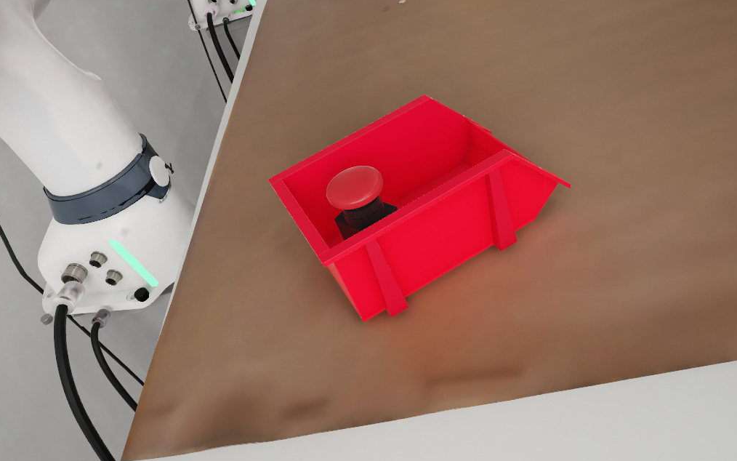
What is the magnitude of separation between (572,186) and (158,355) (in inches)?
13.29

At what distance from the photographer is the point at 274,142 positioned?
24.10 inches

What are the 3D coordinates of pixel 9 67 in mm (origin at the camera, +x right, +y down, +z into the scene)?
(-296, -134, 472)

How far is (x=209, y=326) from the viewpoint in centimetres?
44.1

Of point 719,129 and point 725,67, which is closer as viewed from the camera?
point 719,129

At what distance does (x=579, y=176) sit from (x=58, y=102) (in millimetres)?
462

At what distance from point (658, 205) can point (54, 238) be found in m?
0.60

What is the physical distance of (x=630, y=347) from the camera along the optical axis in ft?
1.08

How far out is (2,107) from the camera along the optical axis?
50.1cm

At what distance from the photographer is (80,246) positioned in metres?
0.63

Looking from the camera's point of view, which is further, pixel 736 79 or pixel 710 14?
pixel 710 14

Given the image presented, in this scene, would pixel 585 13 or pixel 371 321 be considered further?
pixel 585 13

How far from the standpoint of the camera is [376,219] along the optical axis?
39.7cm

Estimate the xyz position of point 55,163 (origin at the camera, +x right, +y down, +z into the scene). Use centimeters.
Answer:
(-30.6, -6.5, 56.1)

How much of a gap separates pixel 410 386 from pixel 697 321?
17.0cm

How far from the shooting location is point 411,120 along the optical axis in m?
0.44

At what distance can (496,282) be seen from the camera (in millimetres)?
389

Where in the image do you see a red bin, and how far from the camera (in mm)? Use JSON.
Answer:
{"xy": [417, 143], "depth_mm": 454}
